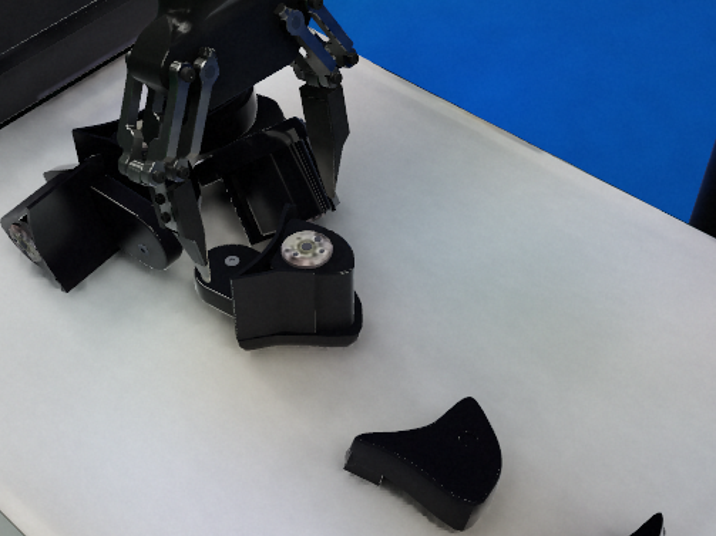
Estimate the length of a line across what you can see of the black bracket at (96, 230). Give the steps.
Real size ≈ 6.8 cm
Endpoints: (52, 276), (134, 192)
Size in pixels = √((134 − 52)² + (276 − 192)²) = 117 px
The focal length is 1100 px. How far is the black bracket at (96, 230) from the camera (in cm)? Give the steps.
Distance = focal length × real size / size in pixels = 1100 × 6.8 / 117 = 63.9 cm
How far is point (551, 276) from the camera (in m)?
0.623
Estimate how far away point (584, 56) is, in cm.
202.2
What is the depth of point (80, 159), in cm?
66.1
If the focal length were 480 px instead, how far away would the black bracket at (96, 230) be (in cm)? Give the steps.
Distance = focal length × real size / size in pixels = 480 × 6.8 / 117 = 27.9 cm
